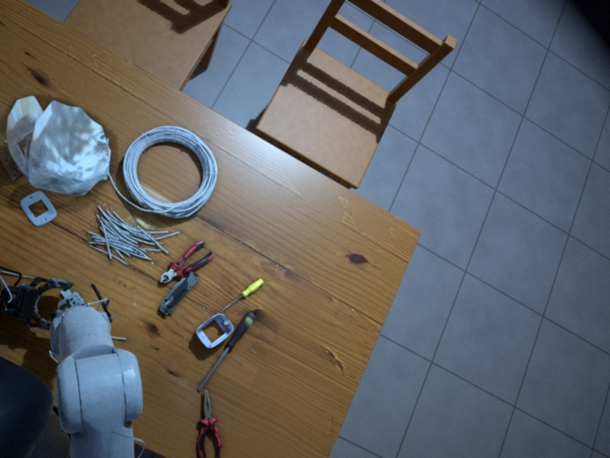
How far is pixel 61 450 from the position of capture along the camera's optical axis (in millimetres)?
943

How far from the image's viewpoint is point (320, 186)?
173.5 centimetres

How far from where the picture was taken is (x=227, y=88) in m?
2.536

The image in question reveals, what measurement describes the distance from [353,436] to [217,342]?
1.094 meters

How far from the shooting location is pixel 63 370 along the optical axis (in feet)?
2.677

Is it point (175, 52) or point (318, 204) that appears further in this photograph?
point (175, 52)

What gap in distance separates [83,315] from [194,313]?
51.7 centimetres

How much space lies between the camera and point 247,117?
2535mm

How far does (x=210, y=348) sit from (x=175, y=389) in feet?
0.440

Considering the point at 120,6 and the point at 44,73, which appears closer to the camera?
the point at 44,73

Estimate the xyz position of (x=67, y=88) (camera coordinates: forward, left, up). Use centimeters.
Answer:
(157.3, 63.6, 37.5)

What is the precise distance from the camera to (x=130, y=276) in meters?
1.522

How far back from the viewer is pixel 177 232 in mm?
1577

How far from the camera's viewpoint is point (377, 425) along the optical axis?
2.426m

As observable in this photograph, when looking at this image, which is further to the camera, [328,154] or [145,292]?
[328,154]

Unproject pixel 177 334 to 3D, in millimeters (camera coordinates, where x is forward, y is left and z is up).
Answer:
(1527, 330, -273)

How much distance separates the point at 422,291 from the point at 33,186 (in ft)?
5.629
